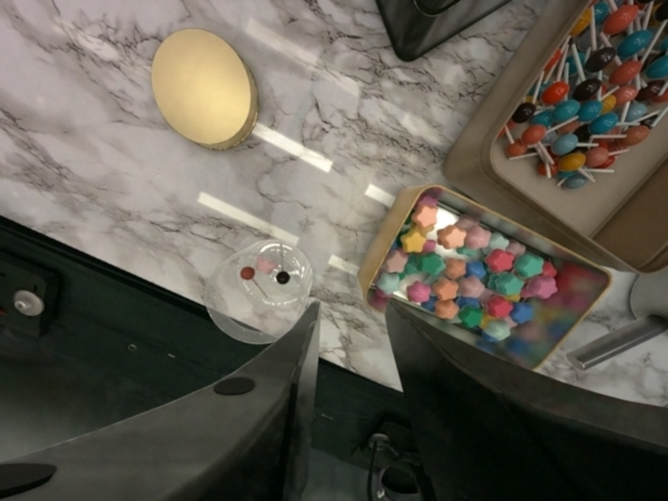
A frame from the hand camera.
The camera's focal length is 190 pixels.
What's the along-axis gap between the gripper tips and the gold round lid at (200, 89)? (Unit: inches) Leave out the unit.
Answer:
5.6
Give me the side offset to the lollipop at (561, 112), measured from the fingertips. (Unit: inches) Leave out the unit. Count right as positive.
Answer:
+6.7
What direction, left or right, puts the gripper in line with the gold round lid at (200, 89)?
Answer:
left
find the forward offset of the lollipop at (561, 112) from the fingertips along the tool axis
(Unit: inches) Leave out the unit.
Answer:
4.8
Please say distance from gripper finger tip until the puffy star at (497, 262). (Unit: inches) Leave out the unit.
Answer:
6.3
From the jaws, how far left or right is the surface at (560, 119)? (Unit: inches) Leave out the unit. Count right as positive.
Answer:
+6.8
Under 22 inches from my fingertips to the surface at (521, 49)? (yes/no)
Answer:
yes
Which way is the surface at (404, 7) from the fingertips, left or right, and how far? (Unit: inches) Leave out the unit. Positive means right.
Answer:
+1.5
